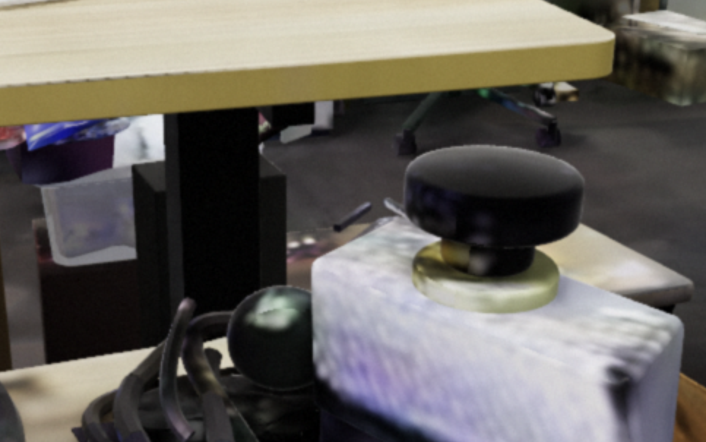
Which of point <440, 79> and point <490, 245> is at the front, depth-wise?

Point <490, 245> is closer.

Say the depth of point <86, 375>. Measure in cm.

48.5 cm.

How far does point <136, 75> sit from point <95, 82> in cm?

Approximately 1.9 cm.

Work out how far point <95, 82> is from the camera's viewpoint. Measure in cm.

Looks like 54.8 cm.

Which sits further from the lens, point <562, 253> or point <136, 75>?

Point <562, 253> is deeper.

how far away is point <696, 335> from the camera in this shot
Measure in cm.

234.1 cm or so.

